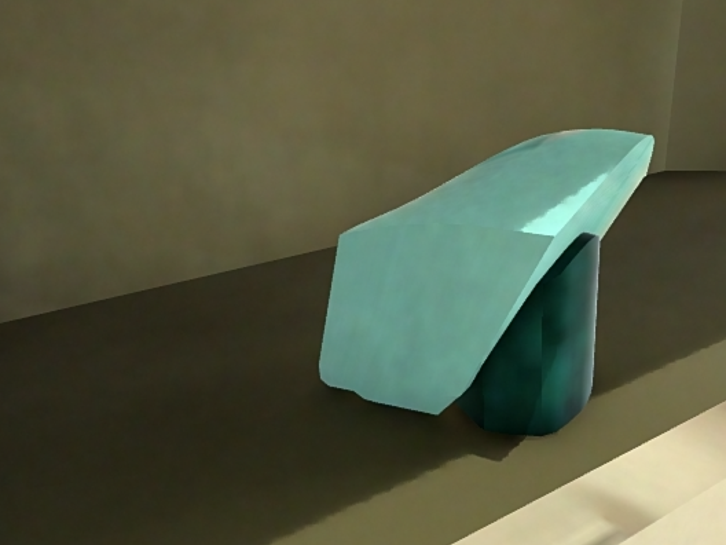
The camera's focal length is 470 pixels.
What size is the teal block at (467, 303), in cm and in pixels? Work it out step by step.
True size ≈ 13.6 cm
Endpoints: (440, 411), (507, 148)
Apparent size = √((507 - 440)² + (411 - 148)²) = 271 px
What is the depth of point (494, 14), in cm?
73.2
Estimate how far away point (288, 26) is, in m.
0.614
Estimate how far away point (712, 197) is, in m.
0.698
